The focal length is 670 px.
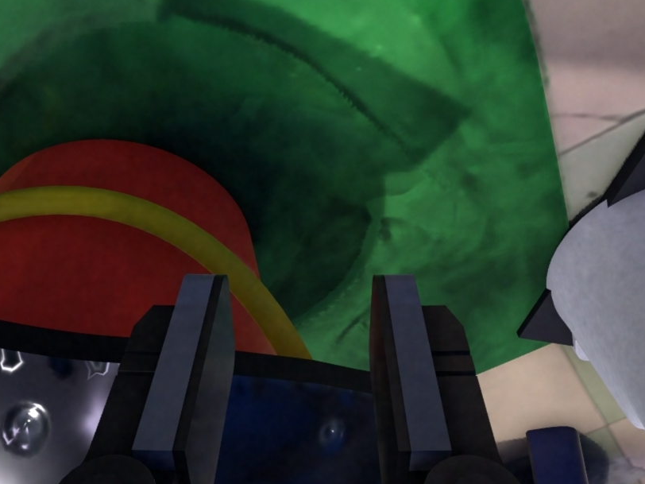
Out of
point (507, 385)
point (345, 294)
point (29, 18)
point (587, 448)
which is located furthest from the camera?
point (587, 448)

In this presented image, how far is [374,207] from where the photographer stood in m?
0.403

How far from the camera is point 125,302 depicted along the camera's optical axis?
246mm

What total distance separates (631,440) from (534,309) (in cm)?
22.8

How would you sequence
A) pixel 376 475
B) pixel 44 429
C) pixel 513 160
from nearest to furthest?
pixel 44 429, pixel 376 475, pixel 513 160

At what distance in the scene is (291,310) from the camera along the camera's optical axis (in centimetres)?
45.3

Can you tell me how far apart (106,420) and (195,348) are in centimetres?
1.5

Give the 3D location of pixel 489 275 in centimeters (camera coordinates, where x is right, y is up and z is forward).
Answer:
(11.2, -2.2, 44.7)

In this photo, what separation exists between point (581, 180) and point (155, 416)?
14.76 inches

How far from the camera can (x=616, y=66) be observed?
1.186 ft

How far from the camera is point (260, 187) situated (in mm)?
387

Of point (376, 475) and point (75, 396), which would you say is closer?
point (75, 396)

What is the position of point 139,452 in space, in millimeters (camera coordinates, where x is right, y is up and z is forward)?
(-23, -26, 84)

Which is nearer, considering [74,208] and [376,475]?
[376,475]

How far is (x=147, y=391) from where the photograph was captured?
0.316 ft

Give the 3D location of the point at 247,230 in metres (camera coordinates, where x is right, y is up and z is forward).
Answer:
(-0.044, 0.007, 0.388)

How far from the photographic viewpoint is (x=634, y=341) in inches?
14.76

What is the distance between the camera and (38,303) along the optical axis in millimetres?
234

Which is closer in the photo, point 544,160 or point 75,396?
point 75,396

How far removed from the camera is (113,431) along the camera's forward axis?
0.297 ft

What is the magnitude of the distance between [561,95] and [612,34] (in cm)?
4.0

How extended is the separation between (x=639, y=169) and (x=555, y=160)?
1.94 inches

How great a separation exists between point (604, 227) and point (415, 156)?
12.8 cm
